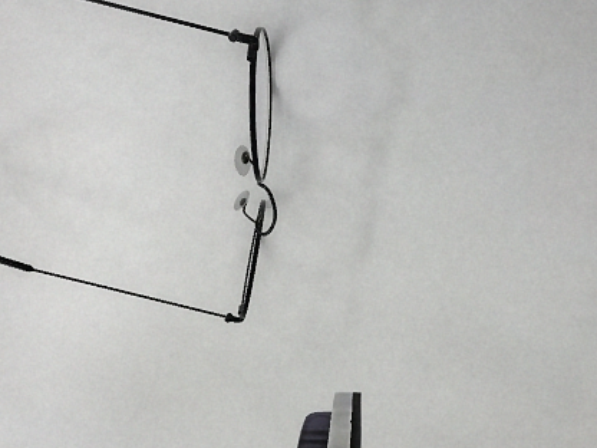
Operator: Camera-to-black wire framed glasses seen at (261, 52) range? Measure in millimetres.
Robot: Approximately 189 millimeters.
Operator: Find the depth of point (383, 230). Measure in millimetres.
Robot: Approximately 246 millimeters.
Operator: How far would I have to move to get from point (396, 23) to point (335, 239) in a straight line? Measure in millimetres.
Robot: Approximately 95 millimeters.
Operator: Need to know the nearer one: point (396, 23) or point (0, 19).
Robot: Point (396, 23).
